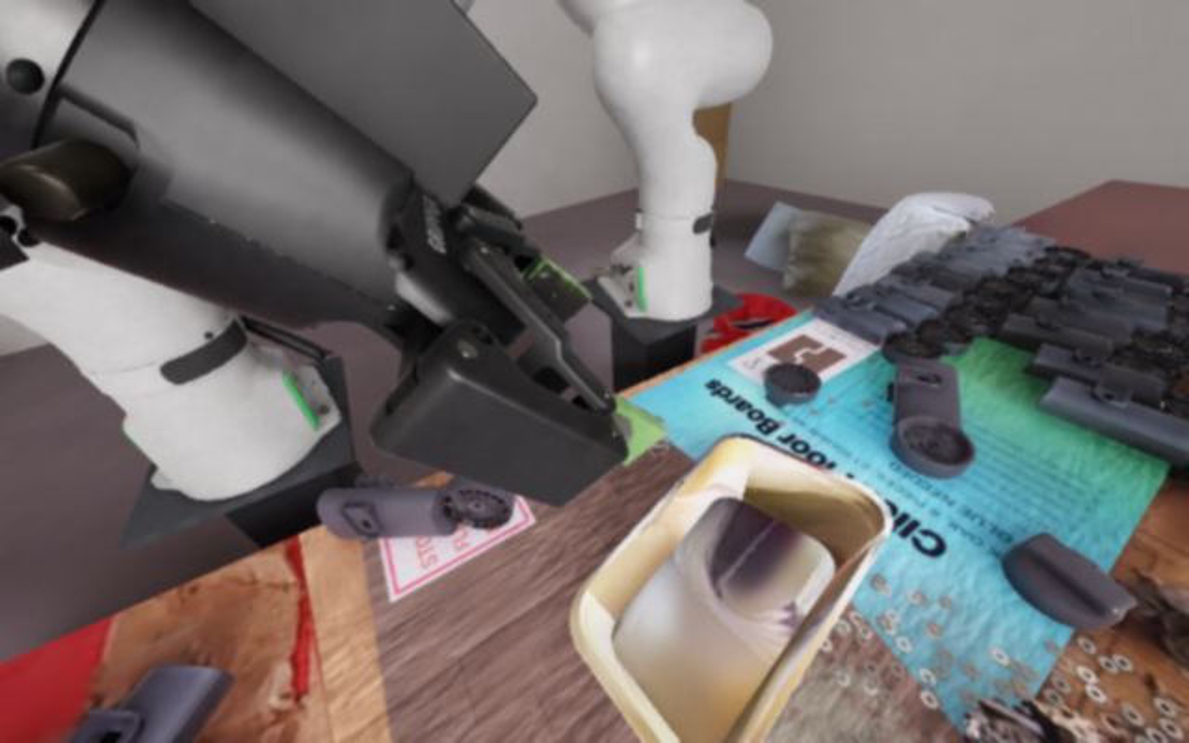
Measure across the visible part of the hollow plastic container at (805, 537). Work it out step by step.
Physical size ≈ 22.9 cm
Edges: (632, 727), (799, 457)
Size in the image = √((799 − 632)² + (727 − 457)²) = 317 px
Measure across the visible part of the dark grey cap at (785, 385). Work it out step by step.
Physical size ≈ 6.4 cm
Edges: (764, 385), (820, 385)
Size in the image = 820 − 764 = 56 px
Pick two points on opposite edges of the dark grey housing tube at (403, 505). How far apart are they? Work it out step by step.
Physical size ≈ 16.6 cm
Edges: (317, 508), (514, 502)
Size in the image = √((514 − 317)² + (508 − 502)²) = 197 px
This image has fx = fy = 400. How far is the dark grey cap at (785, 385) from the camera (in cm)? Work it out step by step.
Depth = focal length × physical size ÷ size in the image = 400 × 6.4 ÷ 56 = 45.7 cm
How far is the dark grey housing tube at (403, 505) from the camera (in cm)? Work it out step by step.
Depth = focal length × physical size ÷ size in the image = 400 × 16.6 ÷ 197 = 33.7 cm
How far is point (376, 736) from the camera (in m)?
0.263
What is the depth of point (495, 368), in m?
0.085
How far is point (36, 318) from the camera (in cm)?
30.0
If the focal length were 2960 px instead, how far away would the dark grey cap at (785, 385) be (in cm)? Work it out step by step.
Depth = focal length × physical size ÷ size in the image = 2960 × 6.4 ÷ 56 = 338.3 cm
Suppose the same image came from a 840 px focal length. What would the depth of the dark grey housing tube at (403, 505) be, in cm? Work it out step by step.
Depth = focal length × physical size ÷ size in the image = 840 × 16.6 ÷ 197 = 70.8 cm
